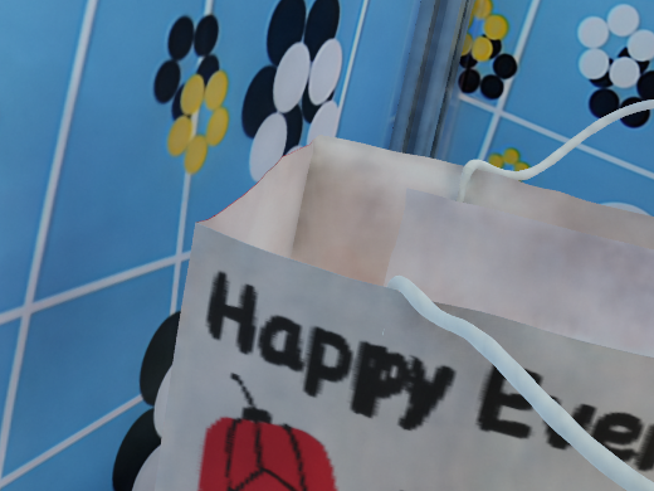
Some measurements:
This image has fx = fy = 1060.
* **viewer distance to point (457, 173) (mm):** 387
* **3D dist point (457, 173) to point (405, 452) (mm):** 135
* **camera depth of point (405, 452) (mm):** 283
* **point (405, 113) distance from viewpoint (mm):** 771
* **point (180, 458) to point (411, 317) depth separation (mm):** 43
